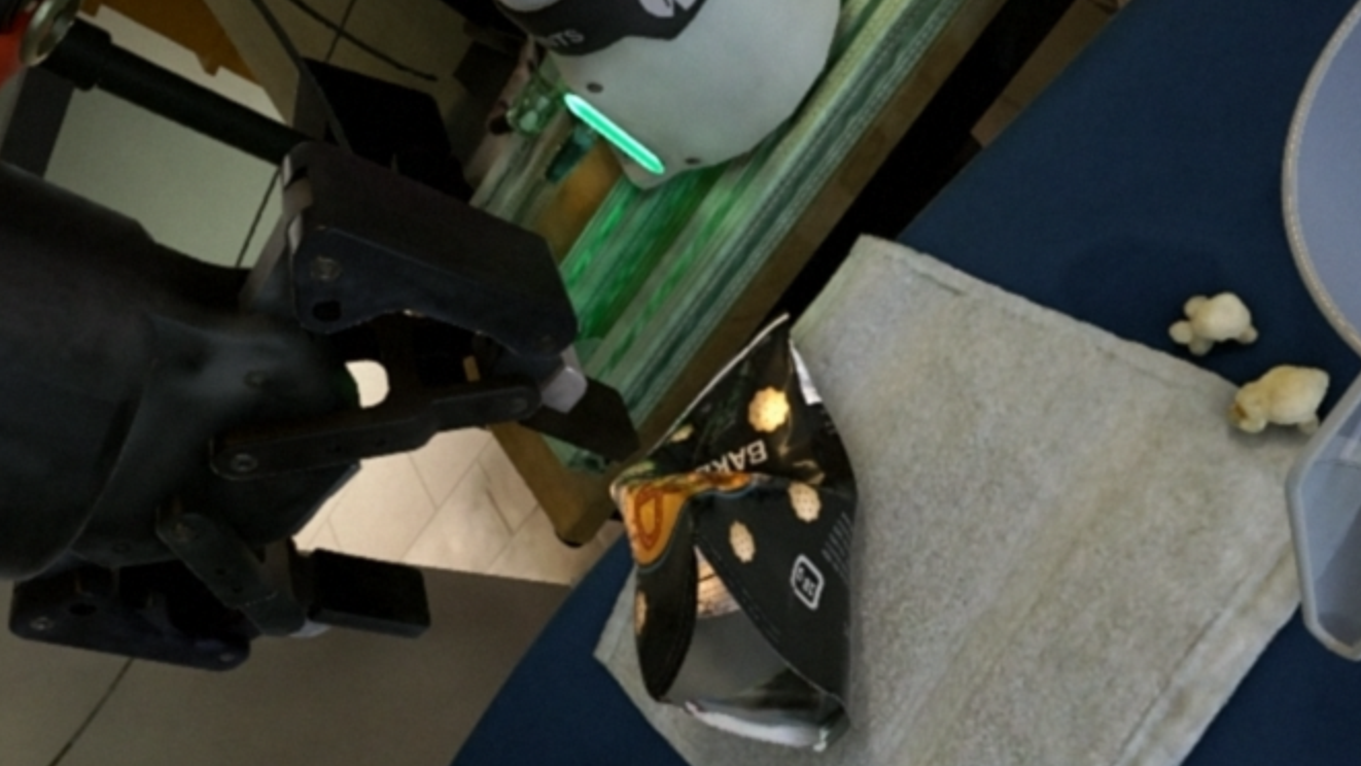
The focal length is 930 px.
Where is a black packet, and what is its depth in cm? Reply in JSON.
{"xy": [727, 521], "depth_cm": 30.7}
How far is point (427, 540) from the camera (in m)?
2.025
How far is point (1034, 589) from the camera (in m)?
0.324
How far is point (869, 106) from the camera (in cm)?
51.7
